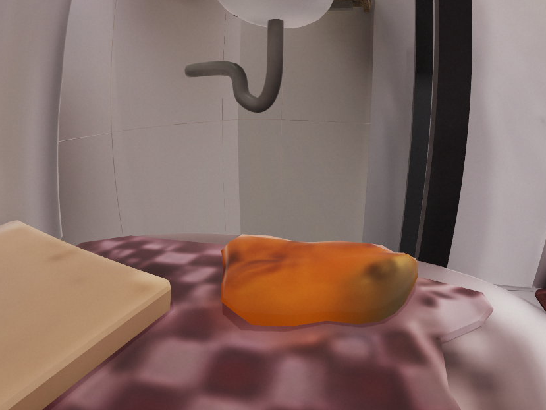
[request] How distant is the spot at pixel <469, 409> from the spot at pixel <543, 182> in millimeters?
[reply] 964mm.
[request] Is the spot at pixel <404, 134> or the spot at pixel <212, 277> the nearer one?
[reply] The spot at pixel <212, 277>.
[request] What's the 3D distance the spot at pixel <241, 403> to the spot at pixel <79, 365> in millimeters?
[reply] 75mm.
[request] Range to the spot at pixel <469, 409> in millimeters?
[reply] 100mm.
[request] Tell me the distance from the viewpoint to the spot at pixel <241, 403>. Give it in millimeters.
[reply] 113mm.
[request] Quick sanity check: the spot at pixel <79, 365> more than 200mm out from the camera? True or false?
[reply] False.
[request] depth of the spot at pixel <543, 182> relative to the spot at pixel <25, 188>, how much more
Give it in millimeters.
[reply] 417mm.
